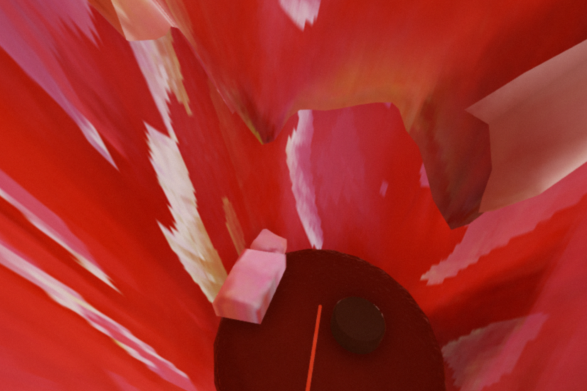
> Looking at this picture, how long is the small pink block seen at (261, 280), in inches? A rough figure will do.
3 inches
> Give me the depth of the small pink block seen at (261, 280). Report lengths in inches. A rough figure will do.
6 inches
